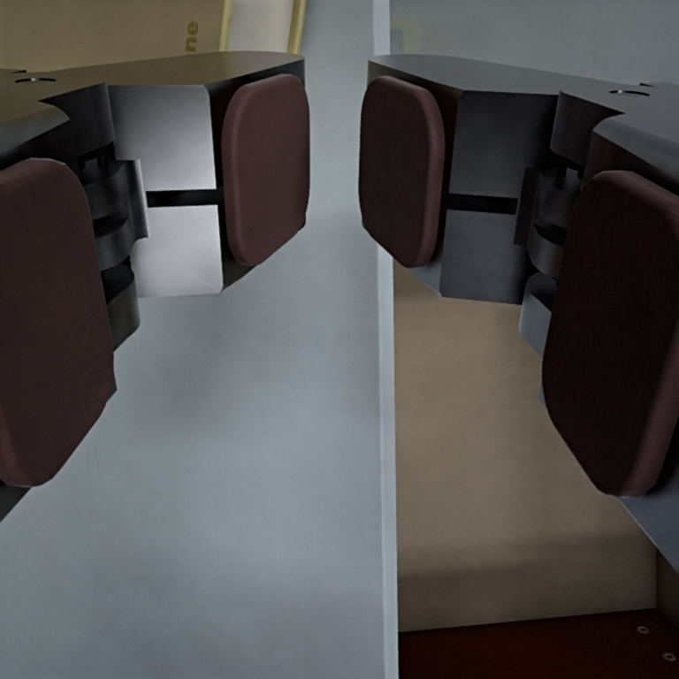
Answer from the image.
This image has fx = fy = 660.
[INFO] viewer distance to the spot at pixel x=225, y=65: 113 mm
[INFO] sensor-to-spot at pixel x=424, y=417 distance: 478 mm
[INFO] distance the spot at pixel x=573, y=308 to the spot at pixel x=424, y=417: 415 mm
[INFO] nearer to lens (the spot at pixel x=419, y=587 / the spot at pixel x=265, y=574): the spot at pixel x=265, y=574
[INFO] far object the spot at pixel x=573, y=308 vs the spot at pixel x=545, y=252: the spot at pixel x=545, y=252
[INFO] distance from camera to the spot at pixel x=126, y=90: 93 mm
